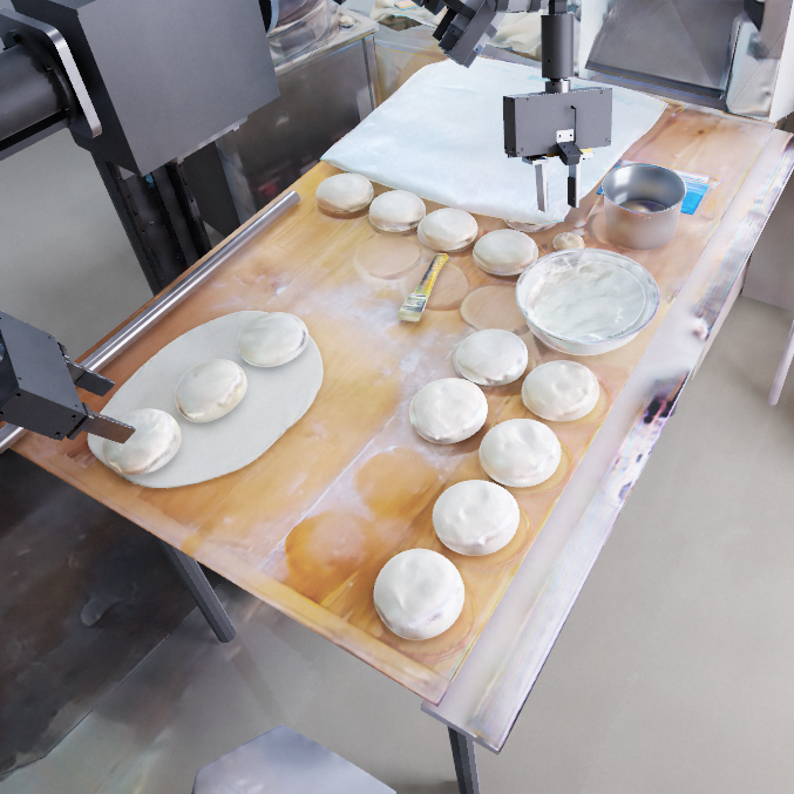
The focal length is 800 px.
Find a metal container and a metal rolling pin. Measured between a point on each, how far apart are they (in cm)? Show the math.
Metal container: at (638, 188), depth ~ 136.2 cm
Metal rolling pin: at (188, 285), depth ~ 128.8 cm
Gap across the image ~ 76.1 cm
Depth gap = 136.2 - 128.8 = 7.4 cm
Distance = sqrt(gap across the image**2 + depth gap**2) = sqrt(76.1**2 + 7.4**2) = 76.5 cm
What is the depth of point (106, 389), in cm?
104.4
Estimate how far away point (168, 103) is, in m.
1.175
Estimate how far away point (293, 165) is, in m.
2.318
